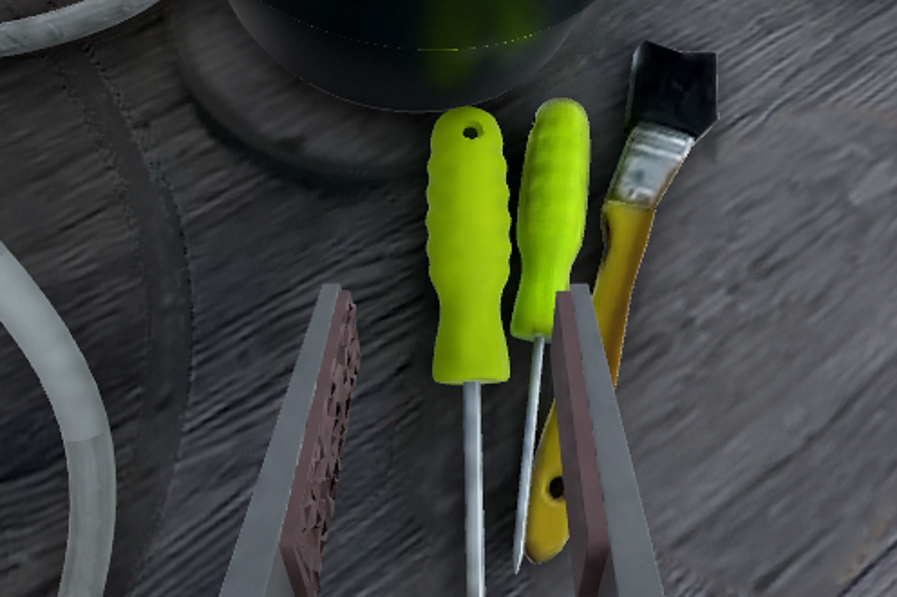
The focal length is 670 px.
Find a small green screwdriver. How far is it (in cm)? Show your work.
Location: (565, 207)
Opposite edges: (513, 558), (564, 97)
Apparent span = √((564 - 513)² + (558 - 97)²) = 464 px
Actual span ≈ 13.5 cm
Distance = focal length × actual span / apparent span = 670 × 13.5 / 464 = 19.5 cm
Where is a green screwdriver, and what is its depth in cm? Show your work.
Location: (469, 167)
Opposite edges: (432, 370), (509, 367)
Apparent span = √((509 - 432)² + (370 - 367)²) = 77 px
Actual span ≈ 2.2 cm
Distance = focal length × actual span / apparent span = 670 × 2.2 / 77 = 19.1 cm
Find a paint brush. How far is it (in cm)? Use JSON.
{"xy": [688, 93], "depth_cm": 22.9}
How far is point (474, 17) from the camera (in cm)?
16.0
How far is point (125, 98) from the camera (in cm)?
21.0
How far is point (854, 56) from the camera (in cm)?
25.9
